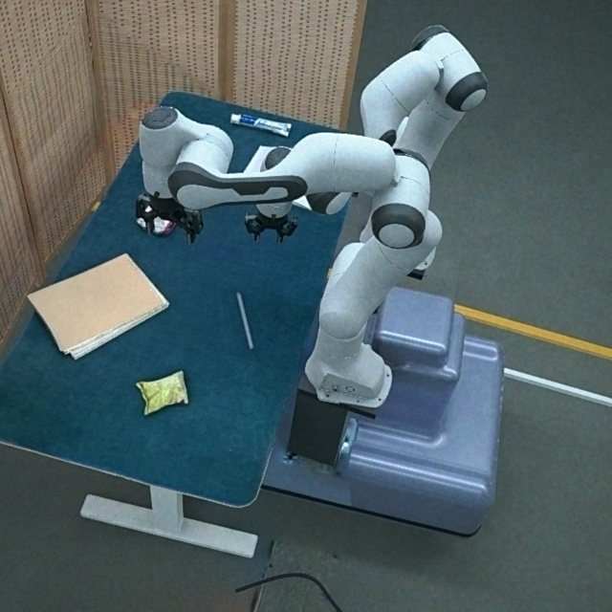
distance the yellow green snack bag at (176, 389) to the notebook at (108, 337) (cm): 25
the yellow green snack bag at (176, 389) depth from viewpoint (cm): 208
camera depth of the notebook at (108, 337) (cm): 218
